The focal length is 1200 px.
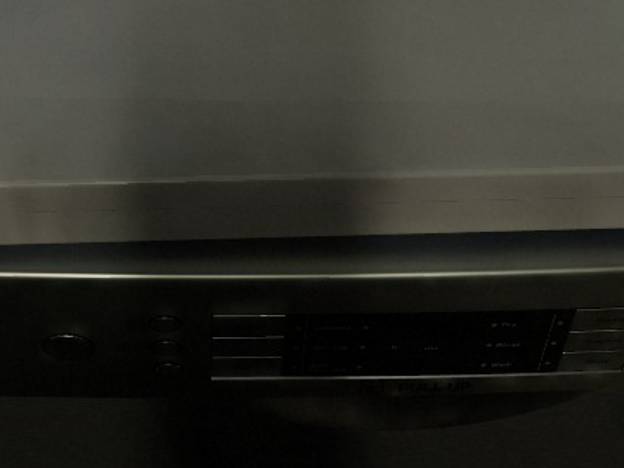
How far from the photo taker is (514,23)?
0.49 meters

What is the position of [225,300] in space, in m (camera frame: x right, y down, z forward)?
(-0.034, 0.027, 0.475)

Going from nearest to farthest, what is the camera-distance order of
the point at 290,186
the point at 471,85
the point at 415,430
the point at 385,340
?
the point at 290,186
the point at 471,85
the point at 385,340
the point at 415,430

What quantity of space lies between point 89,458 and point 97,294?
0.517 feet

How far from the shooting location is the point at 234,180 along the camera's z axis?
0.43 m

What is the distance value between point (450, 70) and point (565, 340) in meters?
0.13

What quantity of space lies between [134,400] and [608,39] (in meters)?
0.26

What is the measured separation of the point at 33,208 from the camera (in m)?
0.44

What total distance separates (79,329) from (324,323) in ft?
0.33

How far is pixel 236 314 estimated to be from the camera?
484 millimetres

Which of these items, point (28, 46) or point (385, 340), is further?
point (385, 340)

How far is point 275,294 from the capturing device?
0.47 meters

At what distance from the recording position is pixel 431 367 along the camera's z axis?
528 mm

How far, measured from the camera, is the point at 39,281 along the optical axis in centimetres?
45.9

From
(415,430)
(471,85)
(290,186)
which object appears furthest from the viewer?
(415,430)

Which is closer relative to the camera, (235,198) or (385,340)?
(235,198)

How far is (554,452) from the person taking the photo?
24.33 inches

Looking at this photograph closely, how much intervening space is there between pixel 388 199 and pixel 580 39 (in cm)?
10.7

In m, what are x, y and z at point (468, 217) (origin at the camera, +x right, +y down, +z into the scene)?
(0.060, -0.006, 0.463)

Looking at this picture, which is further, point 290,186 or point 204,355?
point 204,355

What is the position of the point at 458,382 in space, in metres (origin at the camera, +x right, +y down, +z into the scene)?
(0.065, 0.066, 0.542)

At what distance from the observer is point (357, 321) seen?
1.615 feet

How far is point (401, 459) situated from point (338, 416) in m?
0.06
